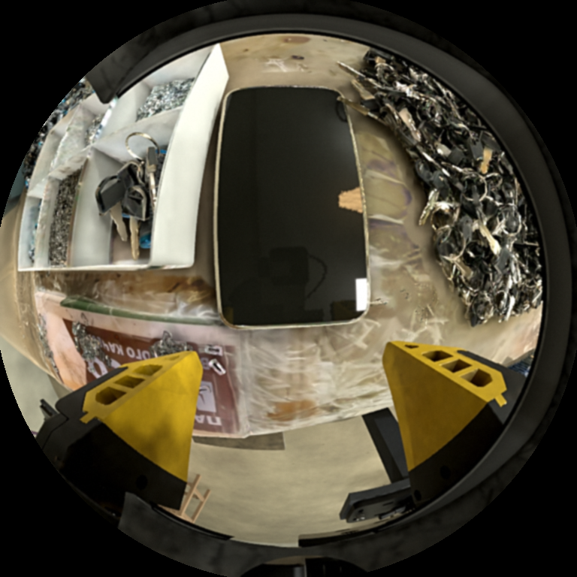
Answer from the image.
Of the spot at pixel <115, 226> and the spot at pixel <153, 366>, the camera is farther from the spot at pixel <115, 226>.
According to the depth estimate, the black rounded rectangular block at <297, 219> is 10.6cm from the camera.
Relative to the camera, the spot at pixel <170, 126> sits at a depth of 7.9cm.
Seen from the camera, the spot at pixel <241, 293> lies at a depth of 10.9cm.
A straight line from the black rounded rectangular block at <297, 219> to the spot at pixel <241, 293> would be 5.1cm long.
